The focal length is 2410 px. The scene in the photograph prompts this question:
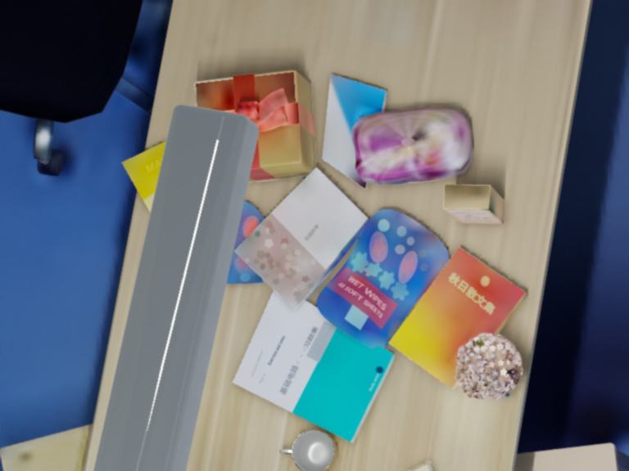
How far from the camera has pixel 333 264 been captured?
4496mm

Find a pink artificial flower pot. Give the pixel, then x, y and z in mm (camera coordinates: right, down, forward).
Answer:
[501, 365], at (331, 231, 4258)

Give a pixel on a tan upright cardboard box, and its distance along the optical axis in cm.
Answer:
[475,202], 430.1 cm

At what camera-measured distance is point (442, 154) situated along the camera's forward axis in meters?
4.44

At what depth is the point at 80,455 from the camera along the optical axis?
4.87 metres

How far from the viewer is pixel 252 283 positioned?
453.8cm

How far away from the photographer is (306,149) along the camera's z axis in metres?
4.48

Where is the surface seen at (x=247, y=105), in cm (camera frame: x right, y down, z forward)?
(-12.2, -23.9, 441.2)

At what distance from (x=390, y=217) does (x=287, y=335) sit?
29.1 cm

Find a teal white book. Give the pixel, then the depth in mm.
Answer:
(323,365), 4464 mm

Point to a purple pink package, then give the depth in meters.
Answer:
(420, 145), 4.450 meters

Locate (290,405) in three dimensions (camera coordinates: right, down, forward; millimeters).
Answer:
(-45, 317, 4468)

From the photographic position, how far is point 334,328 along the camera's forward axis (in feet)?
14.67

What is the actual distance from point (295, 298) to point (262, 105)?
0.36 metres

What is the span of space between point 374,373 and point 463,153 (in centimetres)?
43.8

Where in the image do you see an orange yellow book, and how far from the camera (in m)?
[483, 296], 4.403 m

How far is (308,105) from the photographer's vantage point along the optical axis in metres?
4.53

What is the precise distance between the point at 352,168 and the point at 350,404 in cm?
44.5

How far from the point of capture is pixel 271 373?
14.716 ft

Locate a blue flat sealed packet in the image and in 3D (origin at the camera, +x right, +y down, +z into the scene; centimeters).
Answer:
(350,302), at (6.7, 12.5, 446.0)
